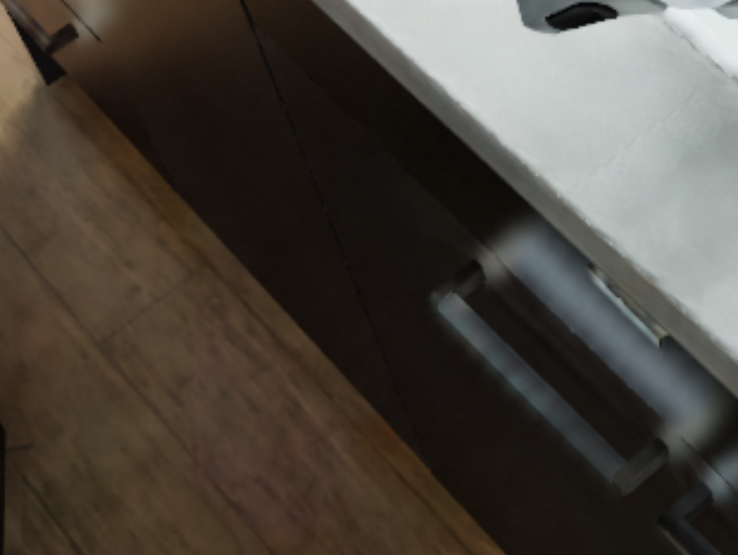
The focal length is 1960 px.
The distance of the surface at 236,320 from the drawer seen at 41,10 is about 36 cm.
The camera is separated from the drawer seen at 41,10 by 195 cm.
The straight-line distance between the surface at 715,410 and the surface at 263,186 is 68 cm.
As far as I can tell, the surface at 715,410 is 93 cm from the camera.
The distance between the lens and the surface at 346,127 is 119 cm.
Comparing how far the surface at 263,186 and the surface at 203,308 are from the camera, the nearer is the surface at 263,186.
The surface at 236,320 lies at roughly 199 cm from the camera.
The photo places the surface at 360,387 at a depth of 176 cm.
